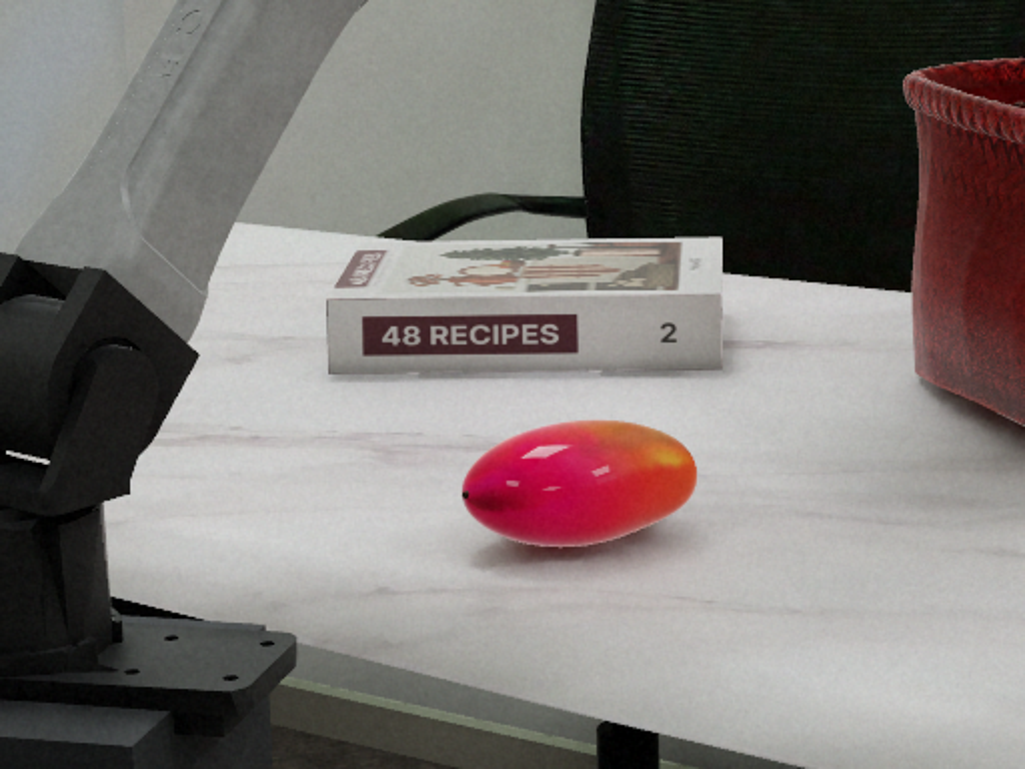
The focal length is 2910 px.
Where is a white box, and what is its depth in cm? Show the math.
Location: (525, 287)
Endpoints: (326, 308), (722, 303)
Size in the image = √((722 − 326)² + (308 − 303)²) = 396 px
Actual size ≈ 21.5 cm
Depth = focal length × actual size ÷ size in the image = 2910 × 21.5 ÷ 396 = 158.0 cm
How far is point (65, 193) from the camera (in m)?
1.143
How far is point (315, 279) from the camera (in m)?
1.847
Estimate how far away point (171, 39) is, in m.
1.160
